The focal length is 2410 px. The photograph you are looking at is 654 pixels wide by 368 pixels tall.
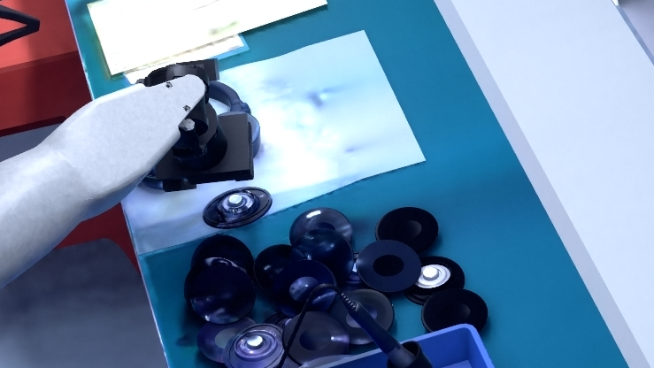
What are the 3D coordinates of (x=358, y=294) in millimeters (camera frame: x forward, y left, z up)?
(2533, -34, -116)

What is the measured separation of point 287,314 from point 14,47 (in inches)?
42.89

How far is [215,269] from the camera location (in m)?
2.581

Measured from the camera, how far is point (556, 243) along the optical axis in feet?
8.431

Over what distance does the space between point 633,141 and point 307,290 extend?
1.290 metres

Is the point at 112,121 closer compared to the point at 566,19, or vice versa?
the point at 566,19

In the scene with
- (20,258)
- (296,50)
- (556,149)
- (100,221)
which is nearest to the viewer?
(556,149)

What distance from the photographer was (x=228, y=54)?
9.723ft

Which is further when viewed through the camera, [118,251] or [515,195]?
[118,251]

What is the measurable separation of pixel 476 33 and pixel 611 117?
12.1 cm

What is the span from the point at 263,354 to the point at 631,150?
4.073ft

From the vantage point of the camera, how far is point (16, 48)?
3.482 metres

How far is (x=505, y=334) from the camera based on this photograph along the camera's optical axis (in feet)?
8.100

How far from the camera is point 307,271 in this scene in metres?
2.564

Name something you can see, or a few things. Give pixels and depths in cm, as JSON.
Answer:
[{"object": "paper sheet", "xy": [149, 26], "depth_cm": 304.0}, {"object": "round speaker plate", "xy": [252, 201], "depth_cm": 270.7}]

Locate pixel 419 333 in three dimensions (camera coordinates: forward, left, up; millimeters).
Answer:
(2494, -96, -154)

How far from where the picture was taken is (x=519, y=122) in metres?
1.309

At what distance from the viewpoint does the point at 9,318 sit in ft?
12.254
